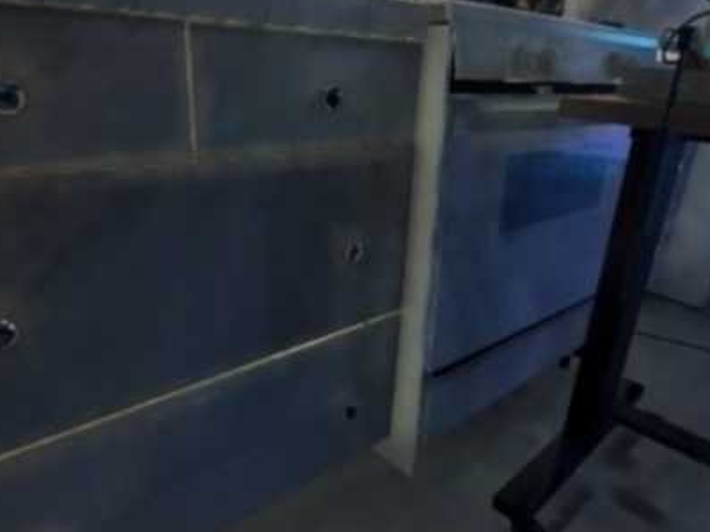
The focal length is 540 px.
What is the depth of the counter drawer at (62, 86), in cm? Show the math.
True size ≈ 15.3 cm
Edges: (62, 8), (62, 171)
Size in pixels = 171 - 8 = 163 px
Depth = focal length * true size / size in pixels = 540 * 15.3 / 163 = 50.7 cm
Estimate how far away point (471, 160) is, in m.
0.906
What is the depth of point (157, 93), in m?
0.586
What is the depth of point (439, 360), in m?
1.034
